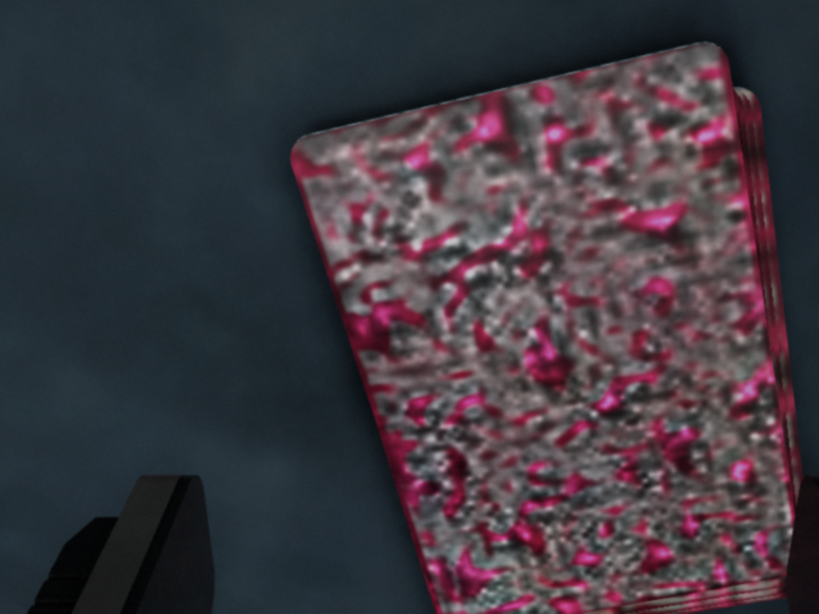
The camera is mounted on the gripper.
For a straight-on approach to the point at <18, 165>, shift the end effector 0.067 metres left and 0.040 metres up.
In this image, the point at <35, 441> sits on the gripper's left.
